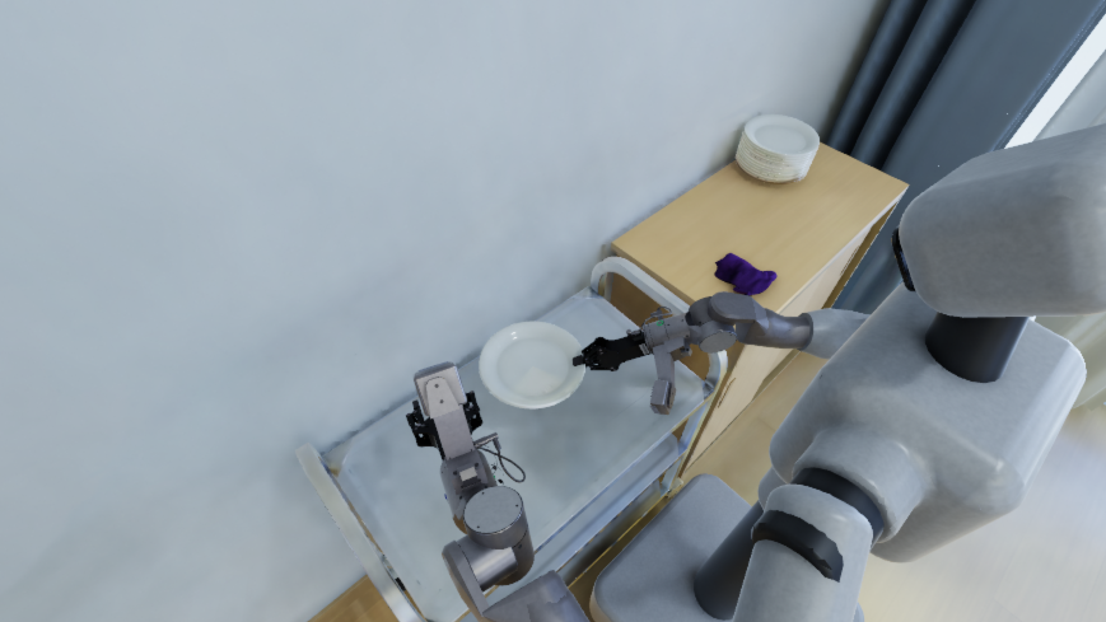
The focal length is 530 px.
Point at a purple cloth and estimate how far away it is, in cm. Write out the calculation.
Position in the image: (746, 275)
Edge pixels: (715, 264), (767, 287)
Span in the image = sqrt((767 - 715)^2 + (287 - 264)^2) = 57 px
Physical span: about 13.1 cm
Depth = focal length * physical span / span in the image = 530 * 13.1 / 57 = 121.8 cm
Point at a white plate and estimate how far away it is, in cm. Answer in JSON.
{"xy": [512, 369], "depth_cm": 99.5}
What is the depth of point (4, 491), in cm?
64.3
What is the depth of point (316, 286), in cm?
78.6
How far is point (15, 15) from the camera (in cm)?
42.8
